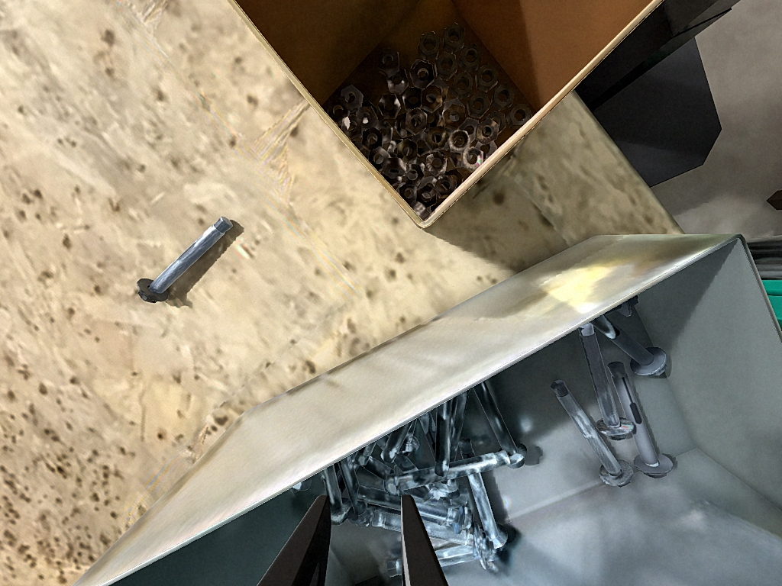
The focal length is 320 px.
Prompt: Q: in the gripper's frame, how should the end effector translate to align with the spot at 192,534? I need it in centimetres. No need to be exact.
Response: left: 7 cm; down: 3 cm

Prompt: How far forward must the end effector still travel before its fingertips come level with the grey metal fastener at pixel 607,455? I need it in centimetres. No need to be exact.
Response: 11 cm

Prompt: Left or right of the gripper: the spot at 570,287?
Response: right

Prompt: Given the gripper's current pointing direction, how far ahead of the fingertips is the sleeve anchor at pixel 415,480? I need it in centimetres. No need to be exact.
Response: 9 cm

Prompt: Tell me the sideways distance I'd have to cover to line up with the grey metal fastener at pixel 607,455. I need it in centimetres. No need to be exact.
Response: right: 16 cm

Prompt: How far apart are the fingertips and the spot at 765,549? I need it in centimetres. No need to be exact.
Response: 23 cm

Prompt: wrist camera vertical offset from the gripper axis to the spot at 570,287
I need it in centimetres. No need to be exact.
Response: up: 5 cm

